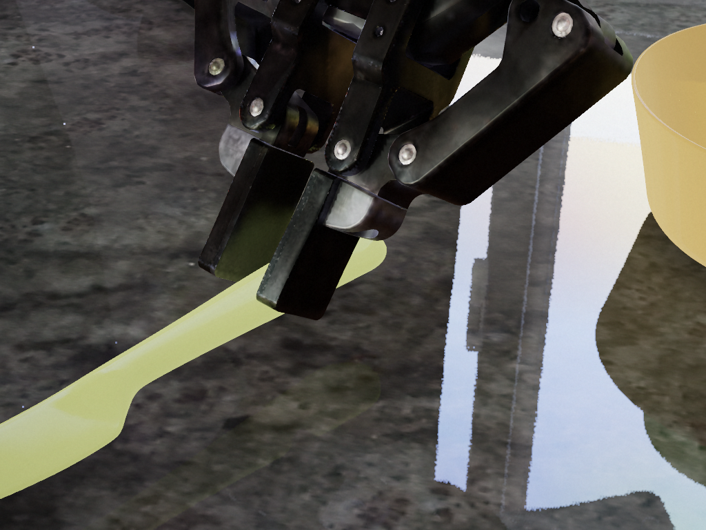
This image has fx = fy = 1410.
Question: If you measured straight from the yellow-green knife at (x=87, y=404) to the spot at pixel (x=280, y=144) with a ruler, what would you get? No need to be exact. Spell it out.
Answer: nine centimetres

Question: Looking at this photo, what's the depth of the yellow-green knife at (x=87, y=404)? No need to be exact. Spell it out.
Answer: thirty-four centimetres

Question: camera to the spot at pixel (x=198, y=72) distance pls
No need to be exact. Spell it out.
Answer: thirty-eight centimetres

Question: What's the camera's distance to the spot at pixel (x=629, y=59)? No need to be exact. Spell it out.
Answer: thirty-four centimetres

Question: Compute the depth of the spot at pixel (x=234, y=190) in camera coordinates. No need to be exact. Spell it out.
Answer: thirty-seven centimetres

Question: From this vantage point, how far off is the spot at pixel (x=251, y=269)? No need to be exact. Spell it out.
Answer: thirty-eight centimetres

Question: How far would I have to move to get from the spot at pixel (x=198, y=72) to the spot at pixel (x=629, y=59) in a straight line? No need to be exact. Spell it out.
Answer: twelve centimetres

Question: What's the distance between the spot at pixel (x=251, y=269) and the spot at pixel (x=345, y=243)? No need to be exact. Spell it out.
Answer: three centimetres

